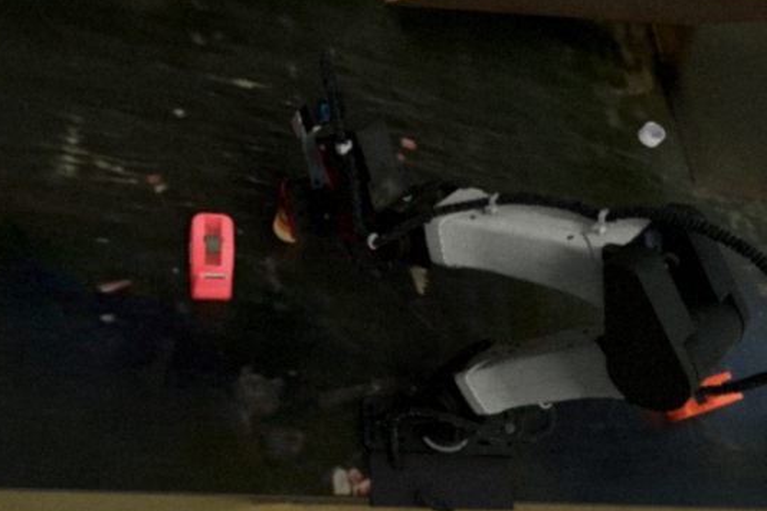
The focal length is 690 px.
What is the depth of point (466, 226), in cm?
58.6
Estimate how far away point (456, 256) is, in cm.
61.2
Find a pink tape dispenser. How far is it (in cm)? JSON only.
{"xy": [205, 281], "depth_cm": 83.1}
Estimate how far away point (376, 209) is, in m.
0.666
